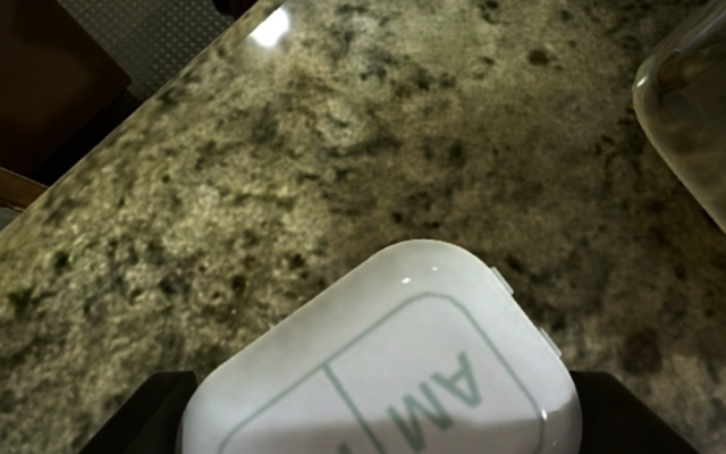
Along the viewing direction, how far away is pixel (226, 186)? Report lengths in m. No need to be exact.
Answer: about 0.12 m
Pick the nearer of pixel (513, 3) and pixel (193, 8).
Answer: pixel (513, 3)
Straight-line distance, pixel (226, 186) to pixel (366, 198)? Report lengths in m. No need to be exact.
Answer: about 0.04 m
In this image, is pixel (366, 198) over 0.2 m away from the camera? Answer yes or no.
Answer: no
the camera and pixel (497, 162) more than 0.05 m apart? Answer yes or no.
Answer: yes
